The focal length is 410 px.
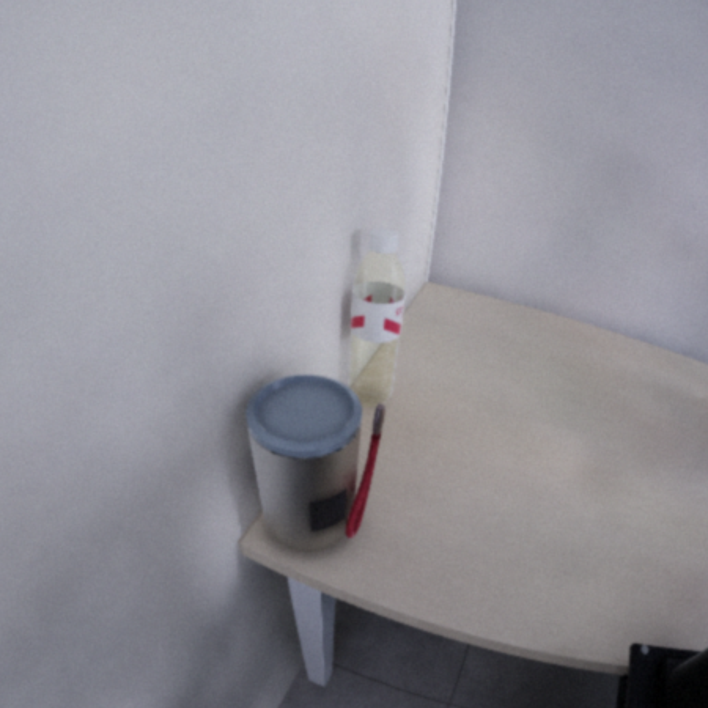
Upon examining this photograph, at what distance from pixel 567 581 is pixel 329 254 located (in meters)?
0.402

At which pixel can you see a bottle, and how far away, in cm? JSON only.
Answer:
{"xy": [373, 285], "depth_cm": 43.2}

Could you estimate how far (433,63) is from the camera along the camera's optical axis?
1.801 ft

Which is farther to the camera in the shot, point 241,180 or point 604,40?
point 604,40

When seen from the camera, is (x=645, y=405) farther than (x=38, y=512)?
Yes

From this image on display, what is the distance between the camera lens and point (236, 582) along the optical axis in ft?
1.232

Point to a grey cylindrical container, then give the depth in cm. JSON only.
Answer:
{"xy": [320, 513], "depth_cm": 31.2}

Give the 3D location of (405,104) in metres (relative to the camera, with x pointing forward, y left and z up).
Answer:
(0.480, -0.069, 0.336)

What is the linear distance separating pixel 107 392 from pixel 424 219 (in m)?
0.673

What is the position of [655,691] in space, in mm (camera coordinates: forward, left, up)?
(187, -250, -273)

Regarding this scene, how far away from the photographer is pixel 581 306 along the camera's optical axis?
2.530 ft

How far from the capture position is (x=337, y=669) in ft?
2.670

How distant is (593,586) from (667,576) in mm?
104

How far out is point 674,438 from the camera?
19.26 inches

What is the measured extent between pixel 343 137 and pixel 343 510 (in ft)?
1.107

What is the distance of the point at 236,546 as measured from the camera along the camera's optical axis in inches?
14.14

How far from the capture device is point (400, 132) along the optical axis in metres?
0.492

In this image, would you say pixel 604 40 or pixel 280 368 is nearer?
pixel 280 368

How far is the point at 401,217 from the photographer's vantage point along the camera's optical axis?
1.968 feet
